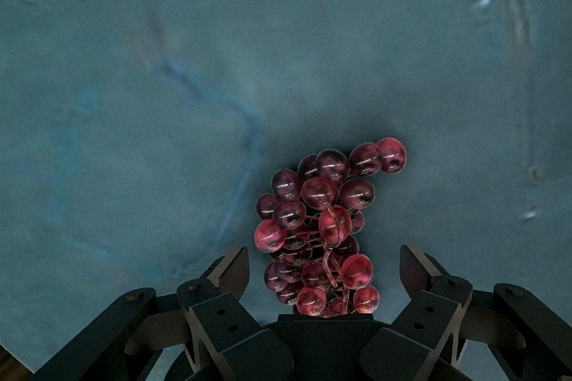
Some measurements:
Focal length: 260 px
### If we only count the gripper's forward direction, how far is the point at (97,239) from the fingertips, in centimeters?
2.1 centimeters

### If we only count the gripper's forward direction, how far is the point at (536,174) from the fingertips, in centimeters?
1.3 centimeters

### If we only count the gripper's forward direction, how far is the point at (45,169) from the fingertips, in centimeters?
1.2 centimeters

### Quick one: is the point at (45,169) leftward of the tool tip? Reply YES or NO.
YES

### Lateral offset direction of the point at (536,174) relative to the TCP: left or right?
Right

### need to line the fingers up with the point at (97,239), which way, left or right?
Left

